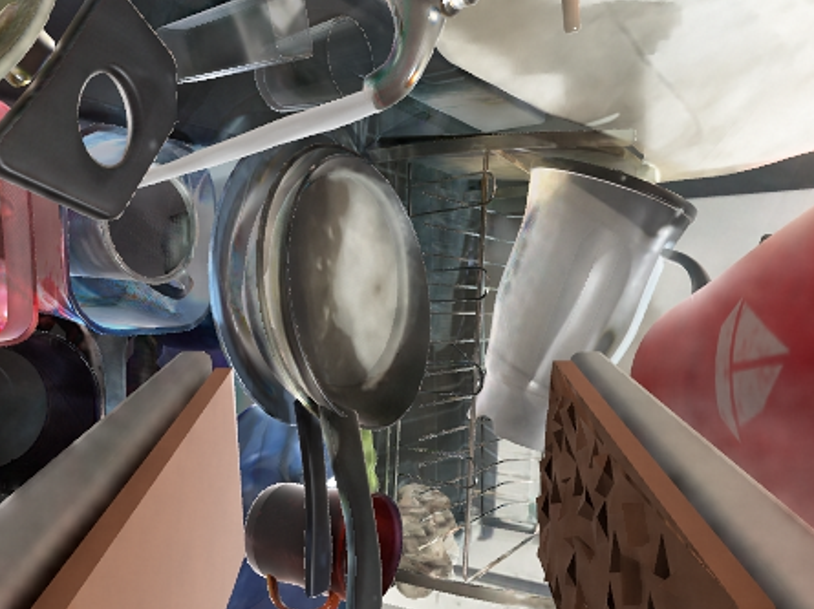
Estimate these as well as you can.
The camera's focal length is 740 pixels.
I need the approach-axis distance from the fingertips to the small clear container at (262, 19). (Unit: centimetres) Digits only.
42

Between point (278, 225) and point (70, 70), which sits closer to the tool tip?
point (70, 70)

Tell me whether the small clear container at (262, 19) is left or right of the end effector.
left

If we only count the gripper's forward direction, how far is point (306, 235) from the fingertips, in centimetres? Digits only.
44

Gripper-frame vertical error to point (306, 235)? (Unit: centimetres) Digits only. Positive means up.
-3

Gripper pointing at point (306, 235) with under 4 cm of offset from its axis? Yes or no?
No

